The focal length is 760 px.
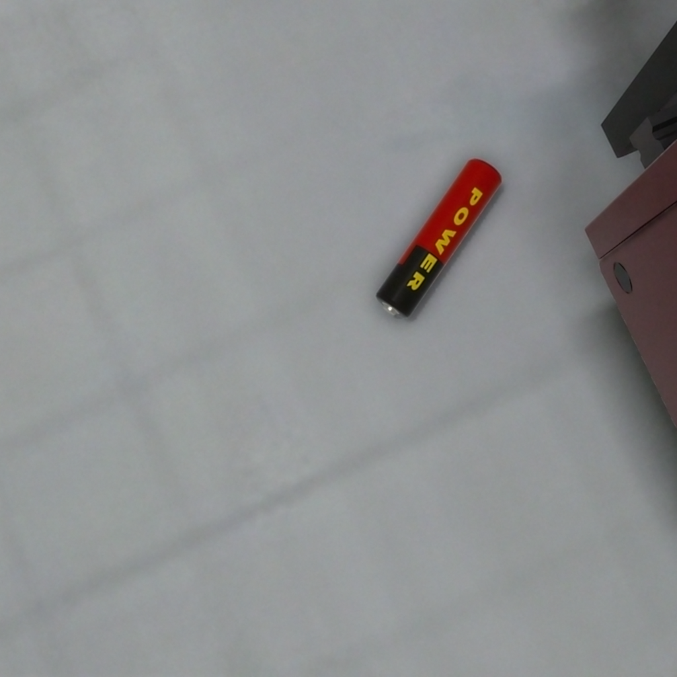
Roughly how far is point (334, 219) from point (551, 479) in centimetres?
8.6

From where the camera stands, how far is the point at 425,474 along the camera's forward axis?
0.618ft

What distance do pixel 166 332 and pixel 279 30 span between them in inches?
3.50

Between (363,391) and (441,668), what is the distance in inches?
2.69

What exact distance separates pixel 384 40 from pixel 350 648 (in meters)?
0.16

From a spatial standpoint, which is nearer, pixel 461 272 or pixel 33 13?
pixel 461 272

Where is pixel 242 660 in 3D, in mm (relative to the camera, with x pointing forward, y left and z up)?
(185, 23, -78)

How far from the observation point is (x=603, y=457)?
0.608ft

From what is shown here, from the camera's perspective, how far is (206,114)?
0.21 metres

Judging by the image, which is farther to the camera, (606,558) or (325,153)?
(325,153)

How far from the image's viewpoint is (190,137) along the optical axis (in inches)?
8.19

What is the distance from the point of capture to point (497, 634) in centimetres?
18.1

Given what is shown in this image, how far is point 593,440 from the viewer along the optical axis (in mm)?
186

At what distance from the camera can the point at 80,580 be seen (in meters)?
0.19

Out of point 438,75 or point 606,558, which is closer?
point 606,558

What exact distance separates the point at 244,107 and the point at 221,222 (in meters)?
0.03

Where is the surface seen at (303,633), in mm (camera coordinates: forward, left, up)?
(185, 9, -71)

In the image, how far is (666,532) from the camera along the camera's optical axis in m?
0.18

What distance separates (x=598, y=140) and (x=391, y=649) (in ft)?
0.45

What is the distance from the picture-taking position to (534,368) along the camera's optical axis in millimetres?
190

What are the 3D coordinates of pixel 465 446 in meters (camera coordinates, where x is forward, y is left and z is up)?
(0.189, -0.031, -0.027)
